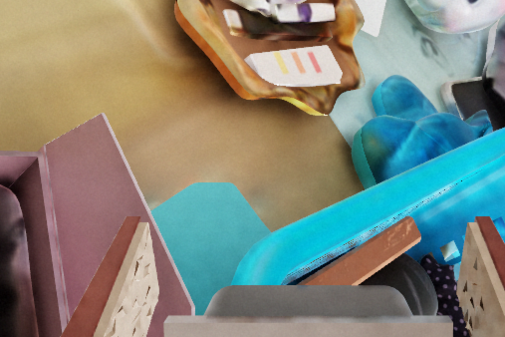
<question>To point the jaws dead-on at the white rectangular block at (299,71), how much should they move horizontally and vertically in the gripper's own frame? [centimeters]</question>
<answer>left: 0.5 cm, then down: 4.9 cm</answer>
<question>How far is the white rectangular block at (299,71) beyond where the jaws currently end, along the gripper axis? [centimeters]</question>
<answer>25.2 cm</answer>
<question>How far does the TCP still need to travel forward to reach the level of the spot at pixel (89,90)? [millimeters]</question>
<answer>174 mm</answer>
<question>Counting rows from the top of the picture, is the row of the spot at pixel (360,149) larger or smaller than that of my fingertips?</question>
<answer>smaller</answer>
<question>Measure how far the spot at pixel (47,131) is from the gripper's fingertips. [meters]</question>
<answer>0.194 m</answer>
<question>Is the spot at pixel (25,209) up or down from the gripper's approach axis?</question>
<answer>down</answer>
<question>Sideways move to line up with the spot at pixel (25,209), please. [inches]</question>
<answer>left: 4.2 in</answer>
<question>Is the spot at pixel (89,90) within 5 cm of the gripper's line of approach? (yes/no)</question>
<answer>no</answer>
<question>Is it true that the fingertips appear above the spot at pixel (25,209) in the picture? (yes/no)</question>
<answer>no</answer>
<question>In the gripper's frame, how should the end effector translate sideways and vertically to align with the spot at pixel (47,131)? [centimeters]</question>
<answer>left: 12.4 cm, then down: 3.7 cm</answer>
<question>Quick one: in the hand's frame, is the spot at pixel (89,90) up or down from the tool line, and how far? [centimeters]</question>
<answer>down: 2.9 cm</answer>
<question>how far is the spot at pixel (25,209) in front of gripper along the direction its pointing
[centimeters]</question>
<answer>7.5 cm</answer>
